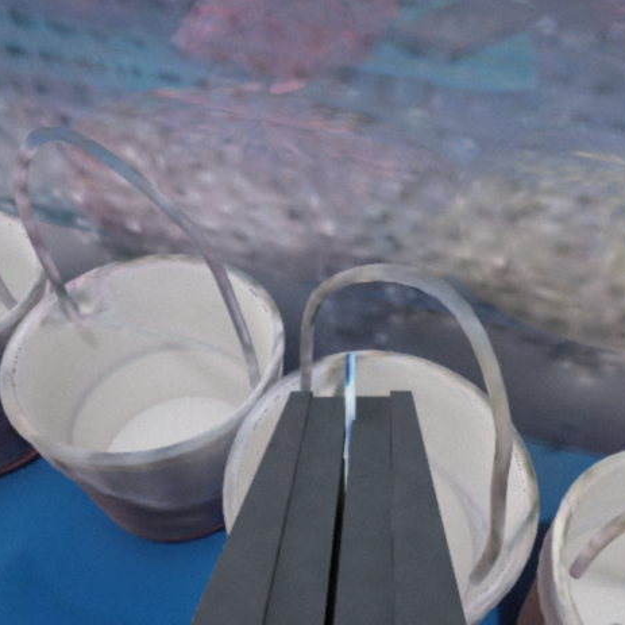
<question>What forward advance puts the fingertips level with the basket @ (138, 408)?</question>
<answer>7.9 cm</answer>
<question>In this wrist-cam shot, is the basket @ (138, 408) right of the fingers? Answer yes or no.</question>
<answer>no</answer>
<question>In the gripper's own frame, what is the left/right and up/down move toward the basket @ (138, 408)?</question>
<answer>left: 8.4 cm, then down: 4.4 cm</answer>
